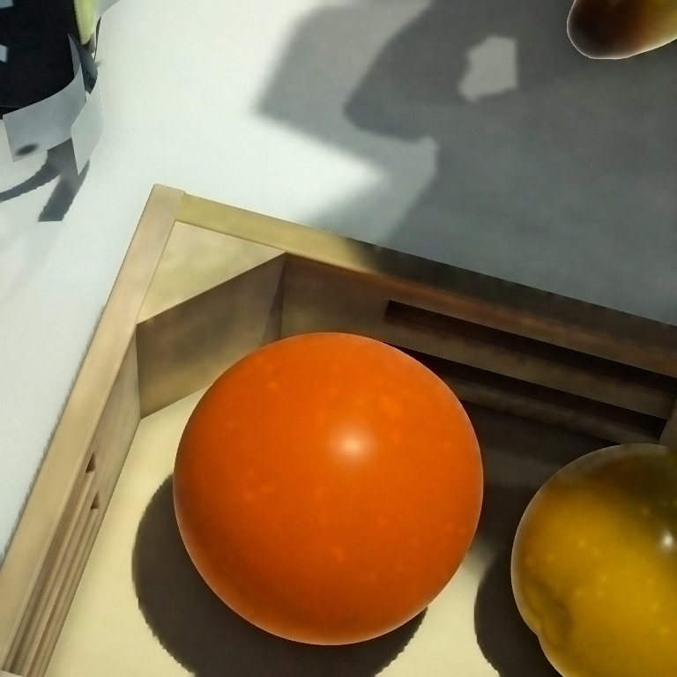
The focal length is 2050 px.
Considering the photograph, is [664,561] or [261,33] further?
[261,33]

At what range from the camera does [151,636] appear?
492 millimetres

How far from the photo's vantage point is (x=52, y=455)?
0.462 m

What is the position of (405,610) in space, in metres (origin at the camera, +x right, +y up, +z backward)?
(0.015, -0.061, -0.459)

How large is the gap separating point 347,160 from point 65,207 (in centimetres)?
7.9

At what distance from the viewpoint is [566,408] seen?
52.1 cm

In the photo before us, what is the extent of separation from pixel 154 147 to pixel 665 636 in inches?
8.20

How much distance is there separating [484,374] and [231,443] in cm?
9.7

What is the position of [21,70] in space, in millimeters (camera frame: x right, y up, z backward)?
(-86, 72, -554)

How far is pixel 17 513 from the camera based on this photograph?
51.3 cm

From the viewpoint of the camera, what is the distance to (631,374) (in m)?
0.504

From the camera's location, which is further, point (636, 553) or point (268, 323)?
point (268, 323)

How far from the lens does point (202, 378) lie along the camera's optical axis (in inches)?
20.56

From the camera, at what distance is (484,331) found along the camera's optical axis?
0.507 m

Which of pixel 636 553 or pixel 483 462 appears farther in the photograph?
pixel 483 462

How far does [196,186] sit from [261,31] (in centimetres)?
5.7

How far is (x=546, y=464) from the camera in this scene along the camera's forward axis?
522 mm
